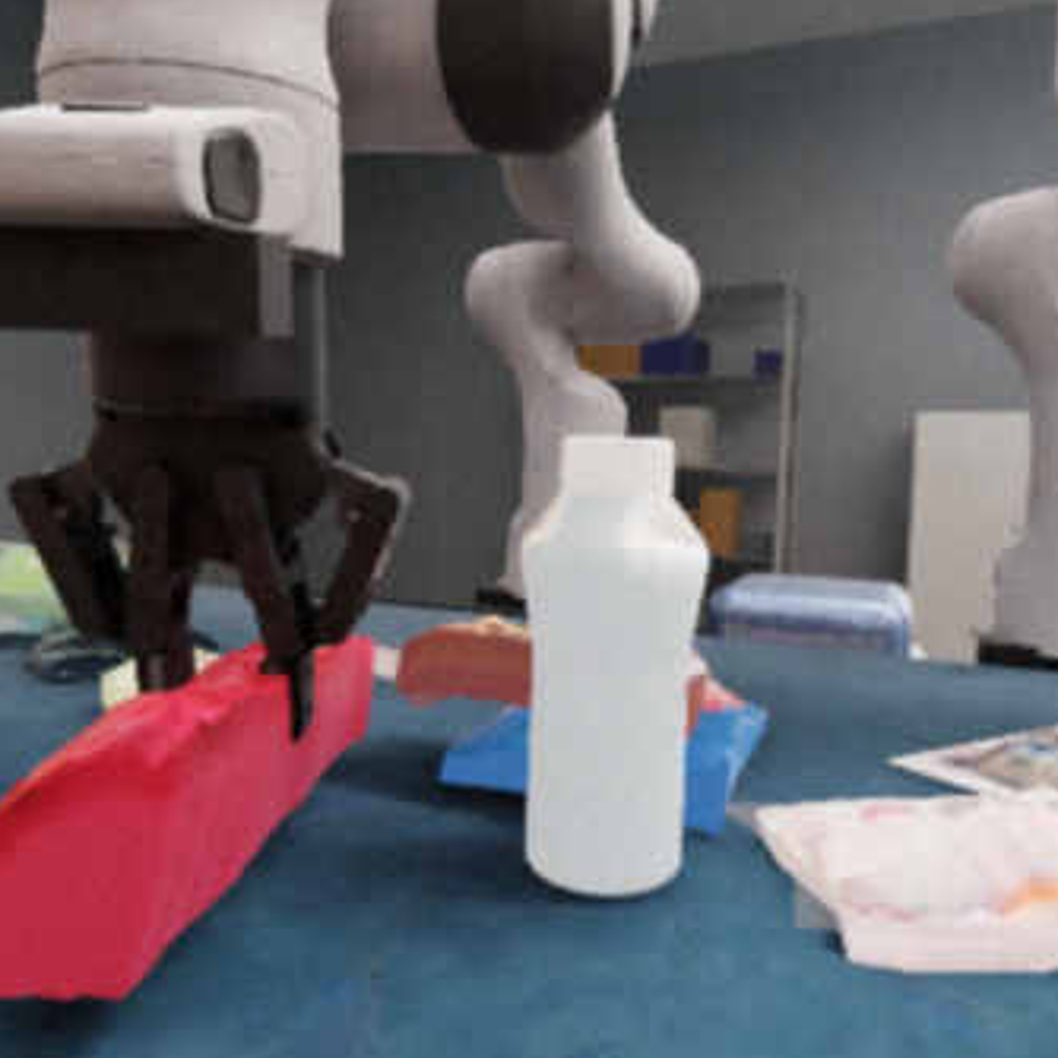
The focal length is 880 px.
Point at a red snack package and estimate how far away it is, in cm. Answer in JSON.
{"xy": [115, 888], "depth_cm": 21.8}
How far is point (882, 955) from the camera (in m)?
0.27
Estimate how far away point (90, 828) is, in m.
0.22
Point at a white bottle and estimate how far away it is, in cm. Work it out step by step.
Location: (628, 584)
Endpoints: (603, 896), (616, 494)
Size in pixels = sqrt((616 - 603)**2 + (896 - 494)**2) = 402 px
Real size ~ 13.9 cm
Depth = focal length * real size / size in pixels = 880 * 13.9 / 402 = 30.4 cm
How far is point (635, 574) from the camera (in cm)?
29.2
